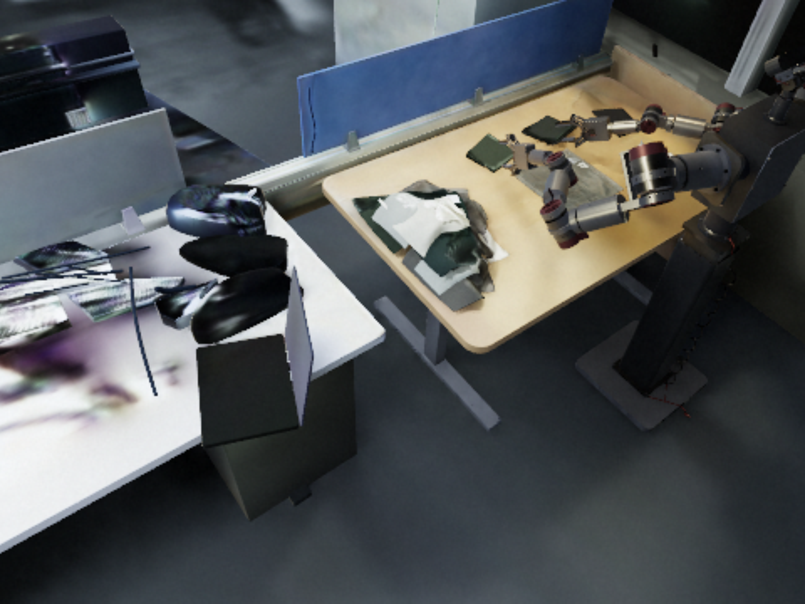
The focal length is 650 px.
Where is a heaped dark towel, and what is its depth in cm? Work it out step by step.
Position in the image: (441, 262)
Opposite edges: (424, 261), (475, 242)
Apparent size = sqrt((475 - 424)^2 + (261 - 242)^2) = 54 px
Real size: about 17.3 cm
Depth = focal length * real size / apparent size = 650 * 17.3 / 54 = 208.2 cm
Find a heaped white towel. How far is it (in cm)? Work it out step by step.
Position in the image: (435, 217)
Opposite edges: (405, 240), (456, 206)
Apparent size = sqrt((456 - 405)^2 + (240 - 206)^2) = 61 px
Real size: about 19.3 cm
Depth = focal length * real size / apparent size = 650 * 19.3 / 61 = 205.7 cm
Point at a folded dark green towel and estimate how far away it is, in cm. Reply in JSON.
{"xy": [540, 131], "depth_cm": 260.2}
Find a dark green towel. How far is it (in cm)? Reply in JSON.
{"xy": [364, 205], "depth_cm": 219.7}
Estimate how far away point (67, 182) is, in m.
1.73
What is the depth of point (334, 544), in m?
2.18
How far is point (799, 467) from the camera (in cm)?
258.9
